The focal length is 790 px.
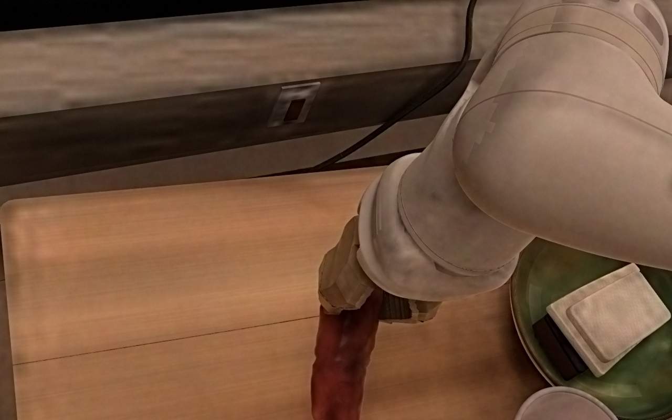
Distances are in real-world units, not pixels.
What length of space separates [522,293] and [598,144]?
470 mm

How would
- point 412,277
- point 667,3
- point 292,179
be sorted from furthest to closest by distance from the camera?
point 667,3 → point 292,179 → point 412,277

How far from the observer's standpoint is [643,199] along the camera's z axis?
30.4 centimetres

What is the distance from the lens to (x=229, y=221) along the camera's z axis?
2.389ft

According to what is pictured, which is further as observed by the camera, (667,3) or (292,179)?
(667,3)

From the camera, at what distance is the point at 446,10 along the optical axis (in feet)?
3.369

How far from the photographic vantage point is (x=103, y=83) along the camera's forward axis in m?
0.812

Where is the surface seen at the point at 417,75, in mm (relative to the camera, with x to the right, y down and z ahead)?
(101, -165, 972)

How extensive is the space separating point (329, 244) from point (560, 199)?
0.446m

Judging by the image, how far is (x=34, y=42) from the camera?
0.821 m

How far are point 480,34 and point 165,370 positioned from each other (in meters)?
0.611

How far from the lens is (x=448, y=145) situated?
385 mm

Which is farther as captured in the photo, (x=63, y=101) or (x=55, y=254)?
(x=63, y=101)

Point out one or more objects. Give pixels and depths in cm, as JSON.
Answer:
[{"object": "dark rectangular block", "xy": [558, 356], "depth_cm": 72.2}, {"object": "off-white stepped block", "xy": [611, 307], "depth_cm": 72.3}]

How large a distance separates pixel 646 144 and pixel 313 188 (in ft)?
1.608

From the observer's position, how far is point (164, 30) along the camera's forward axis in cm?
87.6

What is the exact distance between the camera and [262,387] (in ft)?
2.171

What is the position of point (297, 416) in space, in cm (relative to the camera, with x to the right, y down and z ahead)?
(-3.2, 17.3, 65.9)
